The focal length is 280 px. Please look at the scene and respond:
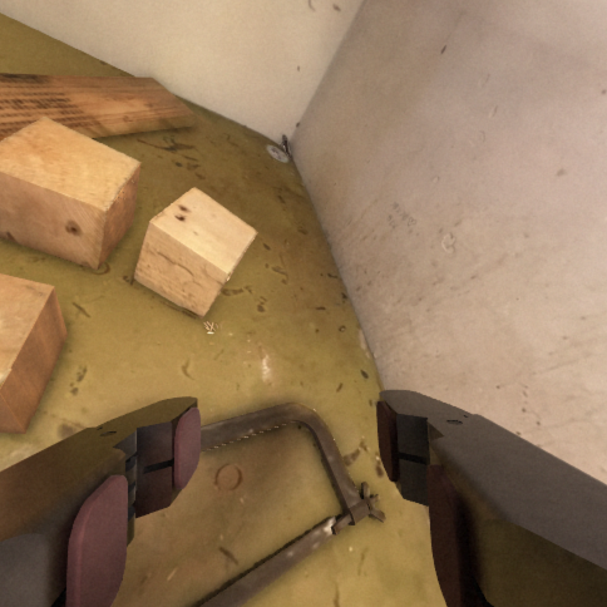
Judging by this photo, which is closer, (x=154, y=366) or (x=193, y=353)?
(x=154, y=366)

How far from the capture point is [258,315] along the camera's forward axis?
13.26 inches

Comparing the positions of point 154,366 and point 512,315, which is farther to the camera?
point 512,315

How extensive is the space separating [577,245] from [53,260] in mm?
455

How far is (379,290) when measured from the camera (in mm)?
403

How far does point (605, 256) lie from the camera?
0.22m

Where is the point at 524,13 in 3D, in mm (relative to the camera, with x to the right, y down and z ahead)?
(219, -288, 279)

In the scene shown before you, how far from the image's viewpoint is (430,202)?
348mm

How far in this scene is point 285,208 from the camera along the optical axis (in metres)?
0.49

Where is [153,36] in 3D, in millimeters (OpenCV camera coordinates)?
(-236, -418, 434)

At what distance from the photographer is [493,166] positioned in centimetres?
29.4

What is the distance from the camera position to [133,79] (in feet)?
1.39

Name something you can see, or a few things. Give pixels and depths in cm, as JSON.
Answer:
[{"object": "hacksaw", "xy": [223, 598], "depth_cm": 18.4}, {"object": "light wooden block", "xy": [195, 262], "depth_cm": 24.3}]

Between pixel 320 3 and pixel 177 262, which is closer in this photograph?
pixel 177 262

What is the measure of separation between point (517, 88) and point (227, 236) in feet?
1.06

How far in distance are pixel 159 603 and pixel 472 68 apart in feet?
1.81

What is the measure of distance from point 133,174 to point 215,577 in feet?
1.06

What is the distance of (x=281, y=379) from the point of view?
306 mm
